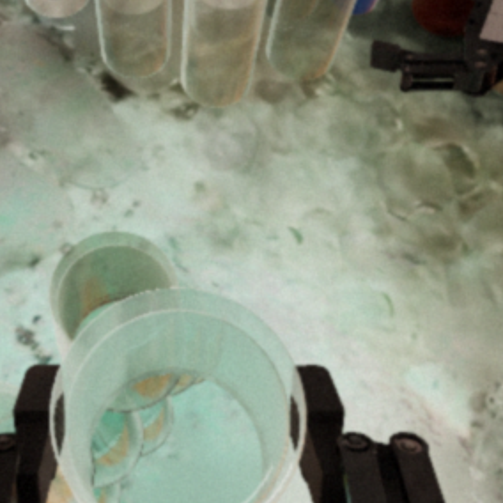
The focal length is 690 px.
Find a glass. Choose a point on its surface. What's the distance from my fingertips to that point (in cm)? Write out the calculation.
Where the fingertips would meet: at (177, 405), depth: about 16.2 cm
Glass: at (170, 404), depth: about 13.8 cm
Ahead = object depth - fingertip depth = 13.8 - 16.2 = -2.4 cm
Right of the fingertips: about -0.2 cm
Down from the fingertips: about -0.5 cm
Total distance = sqrt(ahead^2 + right^2 + down^2) = sqrt((-2.4)^2 + (-0.2)^2 + (-0.5)^2) = 2.5 cm
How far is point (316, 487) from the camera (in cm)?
13.8
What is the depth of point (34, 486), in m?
0.13
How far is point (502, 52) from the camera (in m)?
0.43
